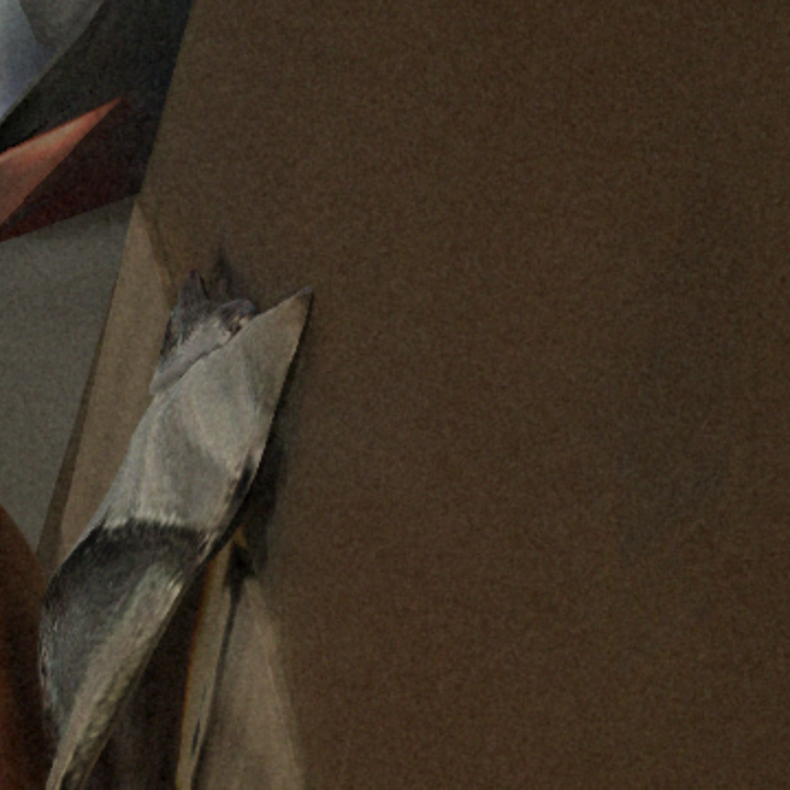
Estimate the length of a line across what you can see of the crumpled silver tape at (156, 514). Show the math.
Real size ≈ 5.3 cm
Edge pixels: (46, 773), (255, 309)
Size in the image = √((255 - 46)² + (773 - 309)²) = 509 px
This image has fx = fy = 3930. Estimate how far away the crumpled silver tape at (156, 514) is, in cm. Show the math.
Depth = focal length · real size / size in the image = 3930 · 5.3 / 509 = 40.9 cm
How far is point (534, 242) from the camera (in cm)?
32.3
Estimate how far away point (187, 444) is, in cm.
41.0
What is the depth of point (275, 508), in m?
0.40
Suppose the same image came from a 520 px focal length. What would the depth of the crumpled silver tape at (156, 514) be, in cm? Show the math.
Depth = focal length · real size / size in the image = 520 · 5.3 / 509 = 5.4 cm
